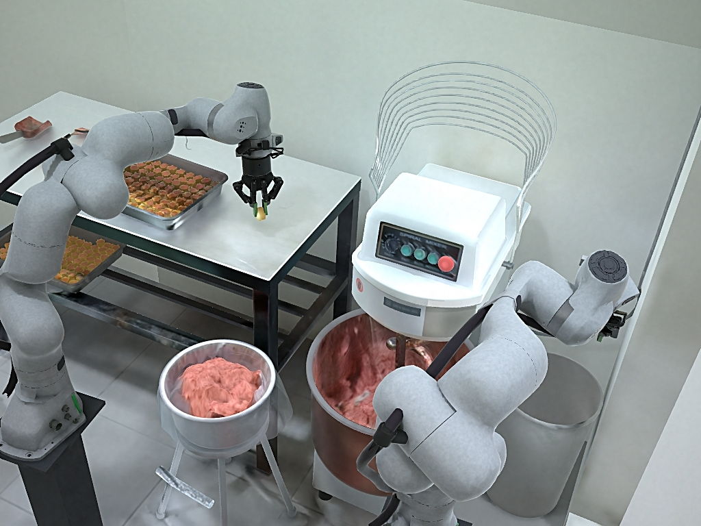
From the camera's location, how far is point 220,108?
1.854 m

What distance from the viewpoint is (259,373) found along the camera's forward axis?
81.44 inches

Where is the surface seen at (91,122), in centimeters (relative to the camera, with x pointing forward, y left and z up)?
(260.2, 87.5, 47.5)

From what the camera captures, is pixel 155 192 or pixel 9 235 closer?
pixel 155 192

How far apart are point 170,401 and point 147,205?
0.558 metres

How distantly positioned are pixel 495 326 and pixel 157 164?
4.682 ft

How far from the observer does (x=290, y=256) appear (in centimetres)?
207.3

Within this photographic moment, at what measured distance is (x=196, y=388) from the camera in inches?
77.99

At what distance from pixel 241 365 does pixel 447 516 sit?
75.5 cm

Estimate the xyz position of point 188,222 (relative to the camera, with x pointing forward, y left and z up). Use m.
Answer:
(2.171, 0.456, 0.115)

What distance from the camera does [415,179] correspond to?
6.587 feet

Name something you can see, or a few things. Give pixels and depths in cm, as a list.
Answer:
- stool [181,485]: 214.2 cm
- white round container [213,342]: 211.9 cm
- mixer bowl [328,442]: 200.8 cm
- gray tray [157,221]: 211.5 cm

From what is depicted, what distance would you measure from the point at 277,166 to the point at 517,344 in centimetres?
141.1

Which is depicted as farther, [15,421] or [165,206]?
[165,206]

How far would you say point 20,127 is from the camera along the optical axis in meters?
2.496

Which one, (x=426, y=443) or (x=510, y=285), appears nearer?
(x=426, y=443)

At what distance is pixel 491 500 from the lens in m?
2.452

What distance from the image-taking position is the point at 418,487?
120.3 centimetres
